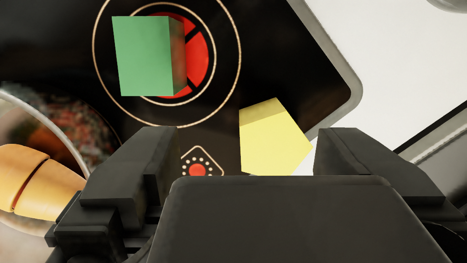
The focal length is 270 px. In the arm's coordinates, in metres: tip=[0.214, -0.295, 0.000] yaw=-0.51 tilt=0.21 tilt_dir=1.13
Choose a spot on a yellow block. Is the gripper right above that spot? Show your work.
Yellow block: at (262, 130)
Going straight down, the gripper lands at: (245, 124)
Error right in the image ≈ 0.008 m
Error up in the image ≈ -0.004 m
Image right, in the arm's axes = (cos(yaw), sin(yaw)) = (cos(-0.51), sin(-0.51)) = (0.873, -0.488)
Image up, in the arm's axes = (-sin(yaw), cos(yaw)) = (0.488, 0.873)
Move = error right × image right + error up × image up = 0.008 × (0.873, -0.488) + (-0.004) × (0.488, 0.873) = (0.005, -0.007) m
Goal = tip + move = (0.214, -0.295) + (0.005, -0.007) = (0.219, -0.302) m
Length of the move = √(0.005² + (-0.007)²) = 0.009 m
Lined up (within 0.02 m)? 0.009 < 0.02, so yes
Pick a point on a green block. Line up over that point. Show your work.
Green block: at (163, 56)
Going straight down, the gripper lands at: (245, 124)
Error right in the image ≈ -0.040 m
Error up in the image ≈ 0.033 m
Image right, in the arm's axes = (cos(yaw), sin(yaw)) = (cos(-0.51), sin(-0.51)) = (0.873, -0.488)
Image up, in the arm's axes = (-sin(yaw), cos(yaw)) = (0.488, 0.873)
Move = error right × image right + error up × image up = -0.040 × (0.873, -0.488) + 0.033 × (0.488, 0.873) = (-0.019, 0.048) m
Goal = tip + move = (0.214, -0.295) + (-0.019, 0.048) = (0.195, -0.247) m
Length of the move = √((-0.019)² + 0.048²) = 0.052 m
Already lined up (within 0.02 m)? 0.052 ≥ 0.02, so no
